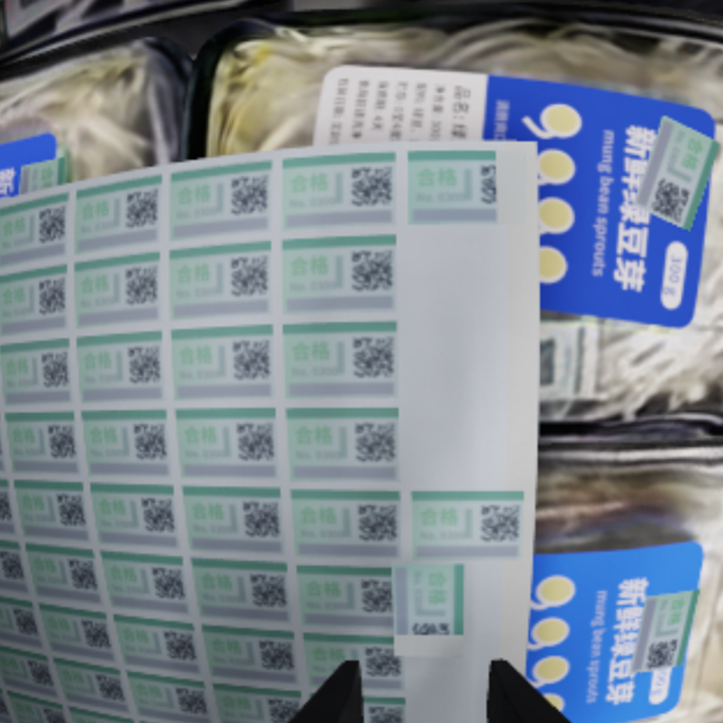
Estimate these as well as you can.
Q1. Grasp planning: width of the green sticker at (x=418, y=633)? (in mm) Use a full sentence.
A1. The green sticker at (x=418, y=633) is roughly 17mm across.

Q2. Let me know the depth of the green sticker at (x=418, y=633). (in mm) Use a full sentence.
A2. From the viewpoint of this photo, the green sticker at (x=418, y=633) is 141mm away.

